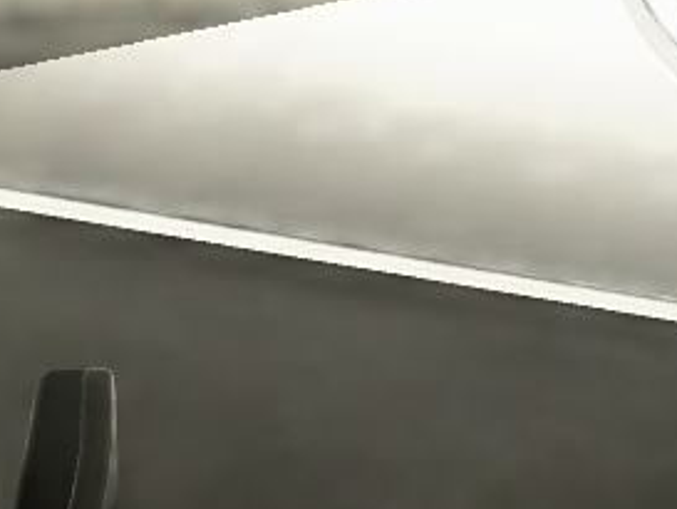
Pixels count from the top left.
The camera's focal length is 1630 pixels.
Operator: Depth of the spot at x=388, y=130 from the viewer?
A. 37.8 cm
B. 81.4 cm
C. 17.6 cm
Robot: A
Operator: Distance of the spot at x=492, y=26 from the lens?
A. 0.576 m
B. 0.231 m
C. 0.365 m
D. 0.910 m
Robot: C
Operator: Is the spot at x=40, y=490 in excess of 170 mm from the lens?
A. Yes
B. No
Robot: B
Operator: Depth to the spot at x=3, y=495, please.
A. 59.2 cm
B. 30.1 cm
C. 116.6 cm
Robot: B
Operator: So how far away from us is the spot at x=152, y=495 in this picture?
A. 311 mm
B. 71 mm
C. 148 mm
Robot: A
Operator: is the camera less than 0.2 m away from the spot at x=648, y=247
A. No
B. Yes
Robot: A
